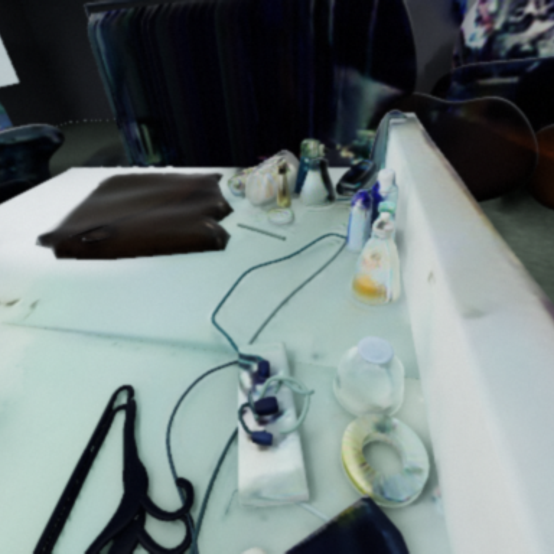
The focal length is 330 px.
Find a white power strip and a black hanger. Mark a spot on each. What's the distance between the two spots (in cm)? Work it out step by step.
White power strip: at (260, 459), depth ≈ 46.4 cm
Black hanger: at (126, 518), depth ≈ 43.7 cm
Gap across the image ≈ 19.1 cm
Depth gap = 46.4 - 43.7 = 2.7 cm
Total distance = √(gap across the image² + depth gap²) = √(19.1² + 2.7²) = 19.3 cm
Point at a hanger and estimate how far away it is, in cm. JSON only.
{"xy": [129, 538], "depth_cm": 42.3}
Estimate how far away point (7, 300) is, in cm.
87.4
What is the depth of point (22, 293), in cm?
89.5
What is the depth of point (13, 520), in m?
0.456
